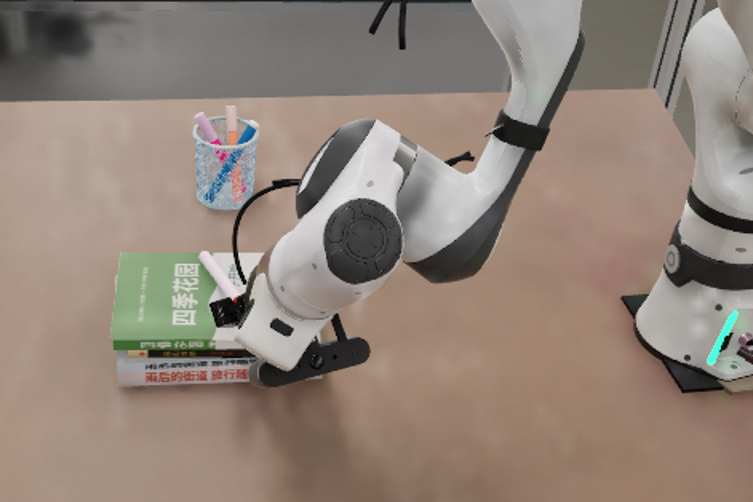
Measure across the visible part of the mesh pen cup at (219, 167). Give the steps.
Physical span ≈ 8.0 cm
Endpoints: (196, 165), (253, 171)
Span in pixels = √((253 - 196)² + (171 - 165)²) = 57 px
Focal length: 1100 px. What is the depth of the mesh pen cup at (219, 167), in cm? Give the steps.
Distance = focal length × physical span / span in pixels = 1100 × 8.0 / 57 = 154.4 cm
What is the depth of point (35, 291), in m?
1.38
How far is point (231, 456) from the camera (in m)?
1.18
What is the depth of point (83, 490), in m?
1.13
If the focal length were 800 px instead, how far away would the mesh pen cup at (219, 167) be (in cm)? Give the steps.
Distance = focal length × physical span / span in pixels = 800 × 8.0 / 57 = 112.3 cm
